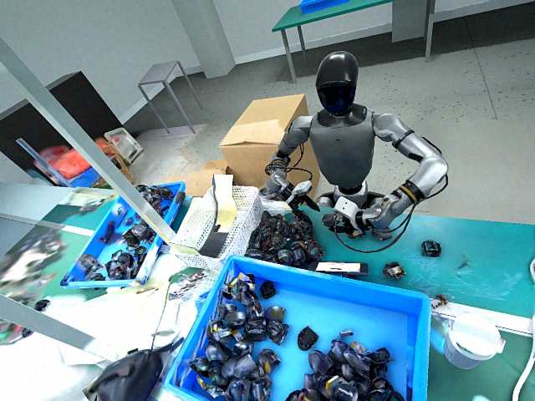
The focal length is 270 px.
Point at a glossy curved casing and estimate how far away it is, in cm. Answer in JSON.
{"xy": [240, 368], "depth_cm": 74.1}
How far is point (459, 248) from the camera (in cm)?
82.5
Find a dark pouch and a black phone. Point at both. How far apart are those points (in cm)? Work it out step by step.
Dark pouch: pixel (121, 381), depth ≈ 78.5 cm
Black phone: pixel (347, 271), depth ≈ 80.8 cm
Offset in the image plane ≈ 73.2 cm
Depth offset = 80.8 - 78.5 = 2.3 cm
Straight-line distance = √(offset in the image plane² + depth offset²) = √(73.2² + 2.3²) = 73.2 cm
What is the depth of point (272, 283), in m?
0.92
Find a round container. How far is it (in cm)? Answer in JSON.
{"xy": [463, 359], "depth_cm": 58.8}
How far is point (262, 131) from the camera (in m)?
1.63
